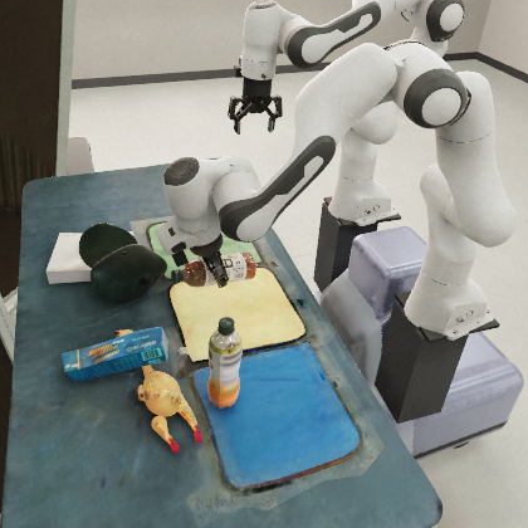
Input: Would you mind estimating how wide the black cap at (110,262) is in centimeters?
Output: Around 21.9 cm.
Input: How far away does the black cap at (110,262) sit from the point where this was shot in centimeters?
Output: Around 130.2 cm.
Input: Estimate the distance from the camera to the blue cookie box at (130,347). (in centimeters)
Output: Around 109.5 cm.
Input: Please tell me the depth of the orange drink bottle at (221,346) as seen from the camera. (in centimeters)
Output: Around 98.1 cm.
